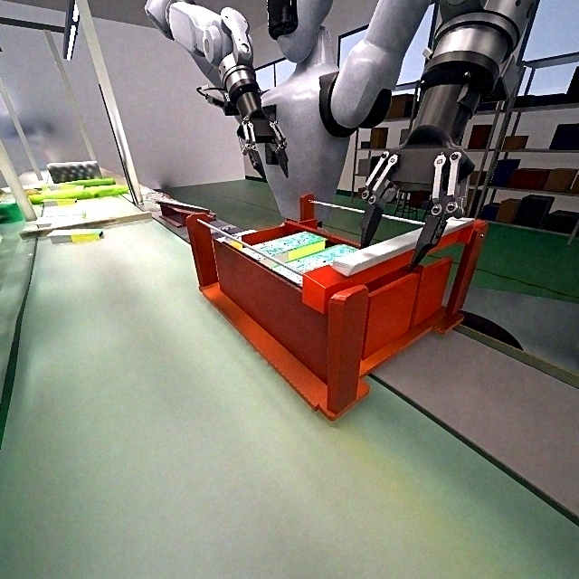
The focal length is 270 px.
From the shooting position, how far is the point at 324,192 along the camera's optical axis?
785 millimetres

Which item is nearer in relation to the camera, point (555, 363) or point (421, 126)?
point (421, 126)

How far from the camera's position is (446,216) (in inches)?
10.64

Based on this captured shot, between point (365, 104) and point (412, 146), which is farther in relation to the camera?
point (365, 104)

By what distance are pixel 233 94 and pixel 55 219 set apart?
1.120 metres

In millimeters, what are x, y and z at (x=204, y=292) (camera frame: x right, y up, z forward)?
(-183, -7, 588)

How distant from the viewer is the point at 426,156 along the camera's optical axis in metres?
0.277

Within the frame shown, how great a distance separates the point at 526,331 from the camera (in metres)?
0.740

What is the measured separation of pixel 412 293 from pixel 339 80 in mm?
485

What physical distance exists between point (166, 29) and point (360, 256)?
915mm

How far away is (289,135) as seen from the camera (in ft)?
2.244

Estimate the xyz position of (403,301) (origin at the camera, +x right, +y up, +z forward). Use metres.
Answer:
(0.168, -0.018, 0.400)

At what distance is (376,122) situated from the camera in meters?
0.629

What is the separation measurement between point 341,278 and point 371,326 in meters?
0.129

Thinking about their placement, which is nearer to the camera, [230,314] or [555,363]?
[230,314]

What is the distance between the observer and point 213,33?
541 mm

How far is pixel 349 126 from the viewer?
616 mm
